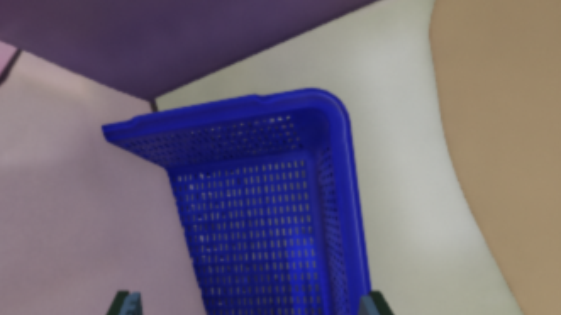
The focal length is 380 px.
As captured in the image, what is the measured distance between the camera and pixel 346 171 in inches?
12.15

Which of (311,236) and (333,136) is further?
(311,236)

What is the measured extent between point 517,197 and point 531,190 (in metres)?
0.013

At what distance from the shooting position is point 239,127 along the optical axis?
1.148 ft

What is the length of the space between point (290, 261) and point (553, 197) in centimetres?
25.0

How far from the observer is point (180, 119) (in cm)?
33.9

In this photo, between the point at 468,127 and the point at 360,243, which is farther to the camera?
the point at 468,127

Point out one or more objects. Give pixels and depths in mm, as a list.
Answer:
- blue plastic basket [339,209]: 309 mm

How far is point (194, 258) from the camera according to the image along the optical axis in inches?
16.98

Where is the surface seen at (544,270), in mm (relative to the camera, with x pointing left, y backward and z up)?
(-236, -373, -103)

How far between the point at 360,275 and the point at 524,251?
0.180 metres

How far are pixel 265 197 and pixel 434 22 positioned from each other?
0.250 metres

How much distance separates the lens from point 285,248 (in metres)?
0.414

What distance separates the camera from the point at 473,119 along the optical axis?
0.397 m

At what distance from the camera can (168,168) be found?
44.3 cm

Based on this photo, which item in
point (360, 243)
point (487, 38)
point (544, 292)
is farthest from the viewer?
point (487, 38)

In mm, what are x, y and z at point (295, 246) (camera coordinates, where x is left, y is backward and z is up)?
(-14, -412, -96)

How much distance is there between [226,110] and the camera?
1.088 feet
